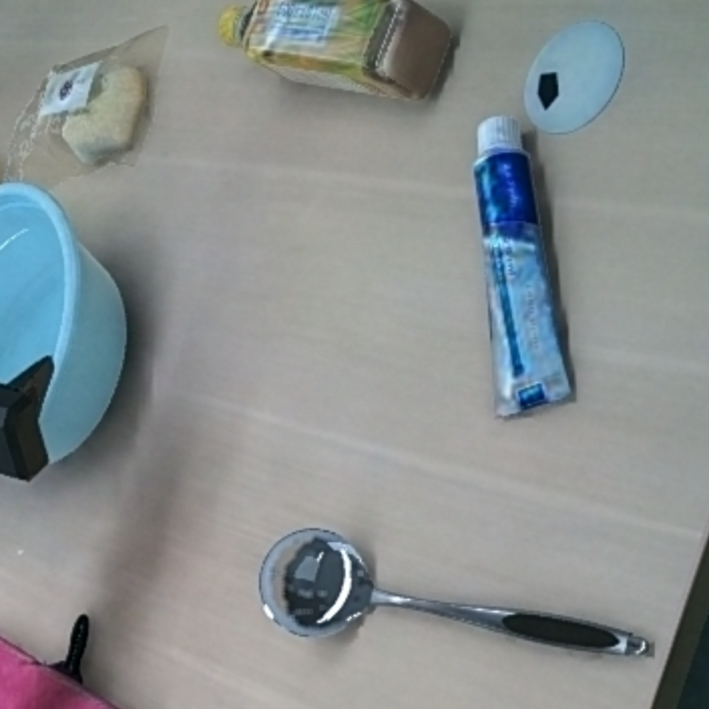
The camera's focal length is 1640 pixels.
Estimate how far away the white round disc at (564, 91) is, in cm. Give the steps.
Actual span ~ 7.4 cm
Edges: (540, 128), (608, 26)
Apparent span = sqrt((608 - 540)**2 + (128 - 26)**2) = 123 px
Distance from the camera = focal length * actual span / apparent span = 1640 * 7.4 / 123 = 98.7 cm
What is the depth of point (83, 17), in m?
1.491
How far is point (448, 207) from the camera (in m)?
1.110
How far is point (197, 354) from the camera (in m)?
1.275
